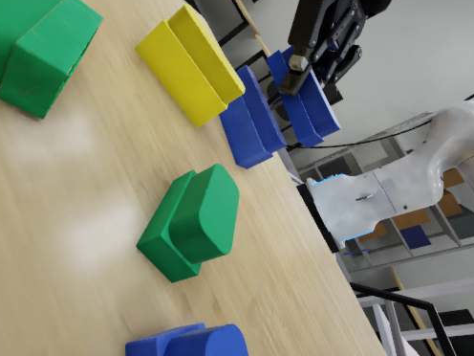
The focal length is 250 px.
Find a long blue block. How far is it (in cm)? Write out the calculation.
Position in the image: (304, 109)
Opposite edges: (298, 90), (322, 141)
Span in the image = sqrt((322 - 298)^2 + (141 - 90)^2) = 56 px
Physical span: about 6.4 cm
Distance from the camera = focal length * physical span / span in the image = 250 * 6.4 / 56 = 28.6 cm
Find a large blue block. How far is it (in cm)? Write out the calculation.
Position in the image: (254, 137)
Opposite edges: (223, 128), (269, 106)
Span in the image = sqrt((269 - 223)^2 + (128 - 106)^2) = 51 px
Physical span: about 6.3 cm
Distance from the camera = focal length * physical span / span in the image = 250 * 6.3 / 51 = 30.9 cm
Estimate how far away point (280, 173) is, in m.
0.456
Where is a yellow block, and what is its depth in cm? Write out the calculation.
Position in the image: (183, 53)
Opposite edges: (159, 23), (226, 108)
Span in the image = sqrt((226 - 159)^2 + (108 - 23)^2) = 108 px
Physical span: about 9.4 cm
Distance from the camera = focal length * physical span / span in the image = 250 * 9.4 / 108 = 21.8 cm
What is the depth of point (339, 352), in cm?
28.6
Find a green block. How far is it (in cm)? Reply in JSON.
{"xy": [186, 222], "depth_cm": 11.9}
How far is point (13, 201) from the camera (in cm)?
9.4
